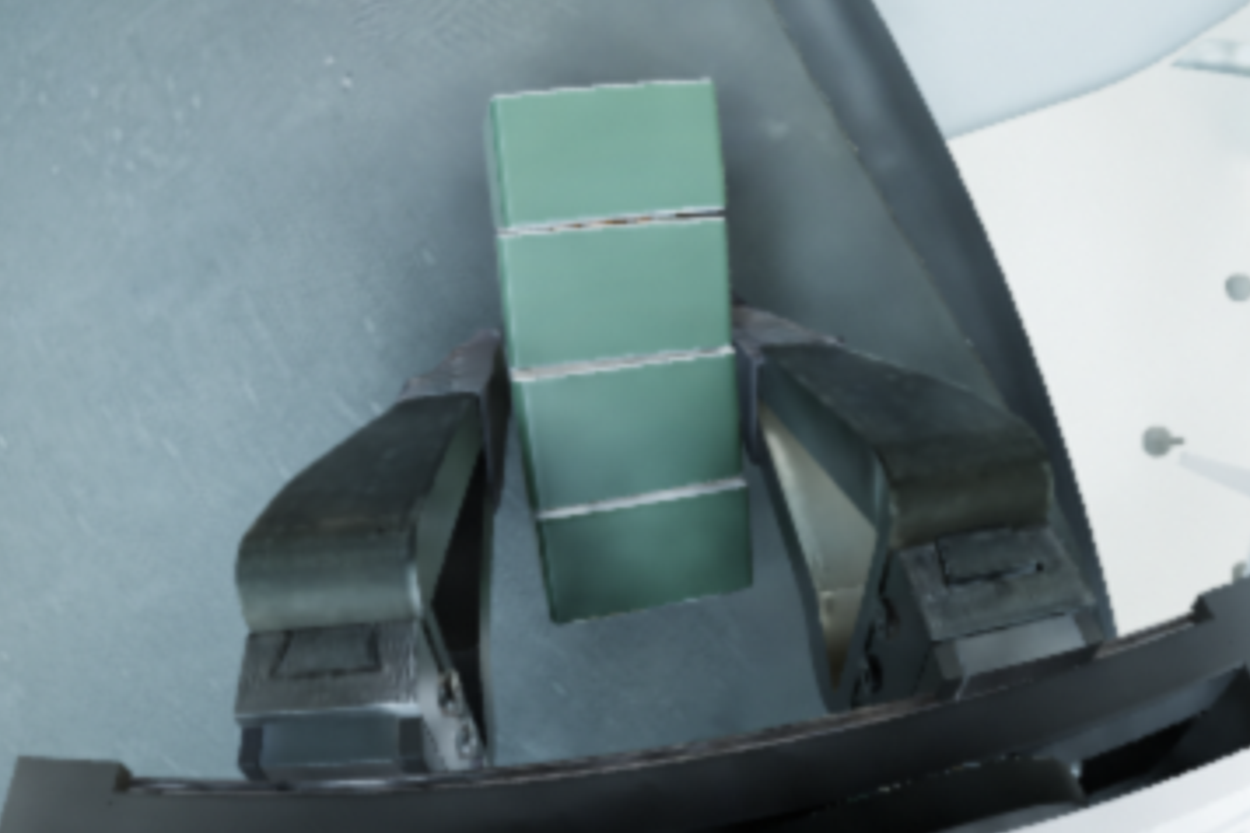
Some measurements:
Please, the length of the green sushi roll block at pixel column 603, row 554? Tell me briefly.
Roughly 1.4 in at its longest.
